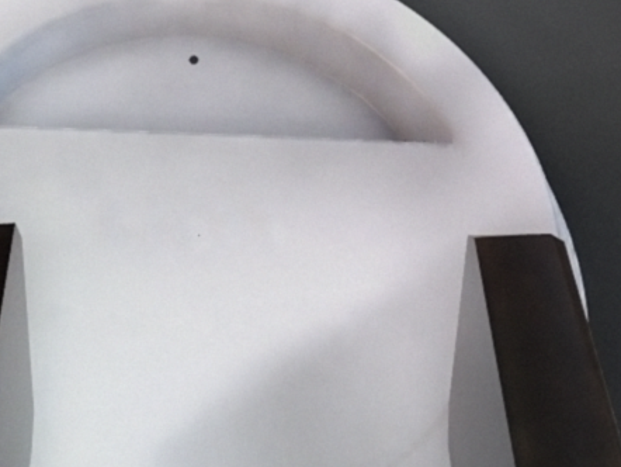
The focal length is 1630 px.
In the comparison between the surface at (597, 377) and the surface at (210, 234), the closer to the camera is the surface at (597, 377).
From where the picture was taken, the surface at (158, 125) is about 177 mm away.
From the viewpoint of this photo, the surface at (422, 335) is 164 mm away.
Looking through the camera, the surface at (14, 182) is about 165 mm away.
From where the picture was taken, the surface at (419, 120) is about 178 mm away.
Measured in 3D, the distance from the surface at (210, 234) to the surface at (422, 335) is 24 mm.
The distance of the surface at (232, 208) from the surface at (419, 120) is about 25 mm.
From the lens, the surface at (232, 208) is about 167 mm away.
